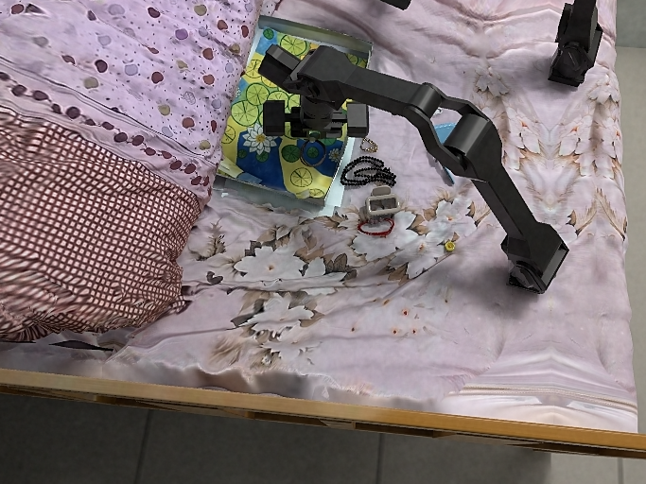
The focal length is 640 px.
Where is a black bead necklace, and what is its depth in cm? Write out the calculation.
Position in the image: (354, 181)
Edges: (343, 171), (389, 171)
Apparent span = 389 - 343 = 46 px
True span ≈ 8.8 cm
Depth = focal length * true span / apparent span = 640 * 8.8 / 46 = 122.4 cm
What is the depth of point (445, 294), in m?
1.149
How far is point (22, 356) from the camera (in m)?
1.104
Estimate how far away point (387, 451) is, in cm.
161.7
